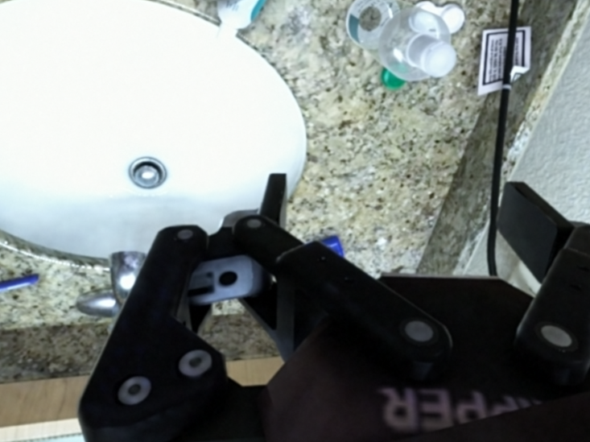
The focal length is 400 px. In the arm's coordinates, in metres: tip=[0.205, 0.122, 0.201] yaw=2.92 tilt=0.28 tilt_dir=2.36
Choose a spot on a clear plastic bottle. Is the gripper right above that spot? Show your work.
Clear plastic bottle: pixel (377, 18)
Spot straight below the gripper: (280, 27)
Gap right in the image ≈ 0.075 m
Gap up in the image ≈ 0.024 m
Image right, in the arm's axes = (cos(yaw), sin(yaw)) = (cos(2.92), sin(2.92)) = (-0.976, 0.220)
Image up, in the arm's axes = (-sin(yaw), cos(yaw)) = (-0.220, -0.976)
Move = gap right × image right + gap up × image up = 0.075 × (-0.976, 0.220) + 0.024 × (-0.220, -0.976) = (-0.078, -0.007) m
Target = tip + move = (0.205, 0.122) + (-0.078, -0.007) = (0.127, 0.115) m
Distance to move = √((-0.078)² + (-0.007)²) = 0.078 m
Lined up (within 0.02 m)? 0.078 ≥ 0.02, so no
